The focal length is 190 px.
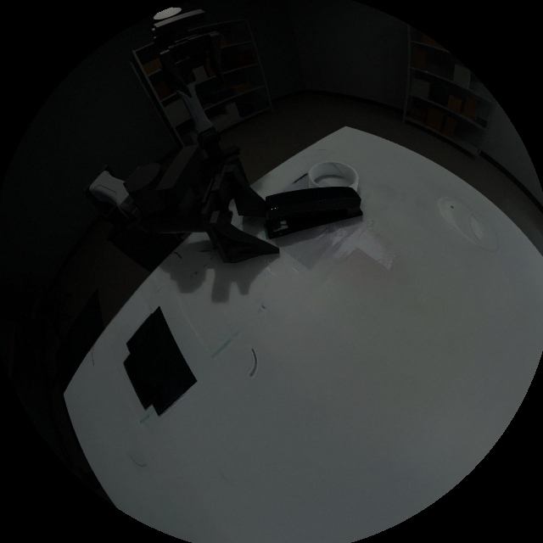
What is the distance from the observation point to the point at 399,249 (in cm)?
26.1

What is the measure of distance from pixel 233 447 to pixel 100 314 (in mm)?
1929

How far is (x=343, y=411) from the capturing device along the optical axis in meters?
0.18

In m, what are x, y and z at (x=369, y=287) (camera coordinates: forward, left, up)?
(0.247, -0.136, -0.022)

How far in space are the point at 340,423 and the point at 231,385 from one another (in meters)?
0.15

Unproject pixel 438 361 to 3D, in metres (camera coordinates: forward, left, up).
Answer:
(0.175, -0.225, -0.121)

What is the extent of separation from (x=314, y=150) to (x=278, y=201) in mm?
277

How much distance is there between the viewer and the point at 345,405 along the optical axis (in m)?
0.18

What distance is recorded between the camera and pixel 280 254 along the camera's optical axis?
11.83 inches

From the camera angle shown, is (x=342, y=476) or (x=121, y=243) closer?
(x=342, y=476)

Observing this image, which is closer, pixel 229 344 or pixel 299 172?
pixel 229 344

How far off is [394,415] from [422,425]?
5.4 cm

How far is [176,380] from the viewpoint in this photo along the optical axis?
238mm

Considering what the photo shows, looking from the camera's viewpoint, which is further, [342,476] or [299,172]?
[299,172]

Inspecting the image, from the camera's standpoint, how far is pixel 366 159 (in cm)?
37.5

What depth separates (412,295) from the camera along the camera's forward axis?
22.5 centimetres

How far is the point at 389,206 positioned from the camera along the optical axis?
11.84 inches
